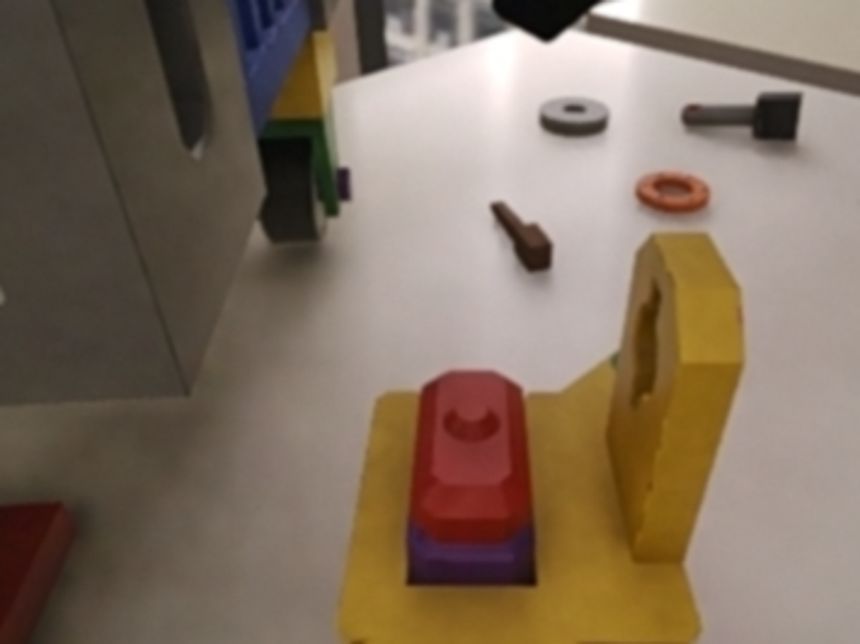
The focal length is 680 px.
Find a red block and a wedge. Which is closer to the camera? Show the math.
Red block: pixel (454, 422), depth ≈ 12.9 cm
Wedge: pixel (519, 231), depth ≈ 32.3 cm
Compare the depths: 12.9 < 32.3
Answer: red block
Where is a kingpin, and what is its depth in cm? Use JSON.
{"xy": [771, 110], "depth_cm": 42.5}
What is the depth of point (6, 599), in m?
0.18
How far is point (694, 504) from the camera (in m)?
0.12
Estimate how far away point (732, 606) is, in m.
0.19
